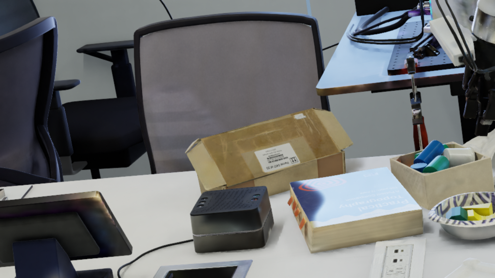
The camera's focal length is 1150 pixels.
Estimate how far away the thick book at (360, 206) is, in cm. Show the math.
Real size: about 20.8 cm
Edges: (295, 218), (413, 198)
Size in the image = sqrt((413 - 295)^2 + (218 - 198)^2) = 120 px
Depth = focal length * real size / size in the image = 1150 * 20.8 / 120 = 199.3 cm
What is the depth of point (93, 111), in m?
3.770
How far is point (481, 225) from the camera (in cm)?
177.6
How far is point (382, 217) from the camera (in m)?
1.863
